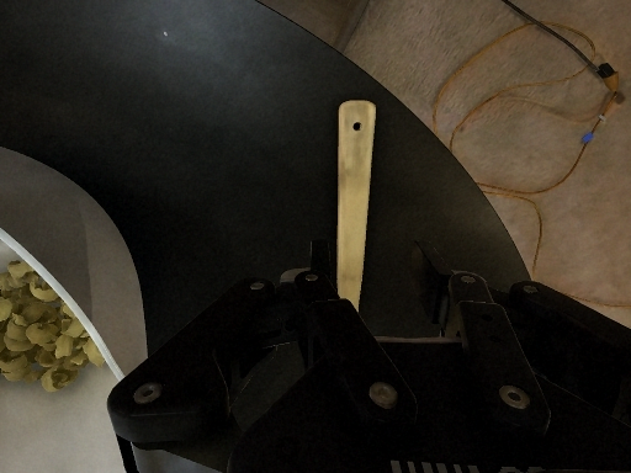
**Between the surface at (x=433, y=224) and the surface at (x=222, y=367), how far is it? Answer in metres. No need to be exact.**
That's roughly 0.23 m.

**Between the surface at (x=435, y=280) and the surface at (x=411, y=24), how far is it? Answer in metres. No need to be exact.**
That's roughly 0.99 m.

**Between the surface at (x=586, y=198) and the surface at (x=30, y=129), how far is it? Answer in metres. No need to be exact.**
That's roughly 1.36 m.

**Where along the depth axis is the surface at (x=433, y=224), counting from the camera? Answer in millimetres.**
The depth is 287 mm.

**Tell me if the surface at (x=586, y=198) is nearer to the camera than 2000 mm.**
Yes.

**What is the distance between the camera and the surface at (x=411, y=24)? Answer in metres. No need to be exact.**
0.91 m.

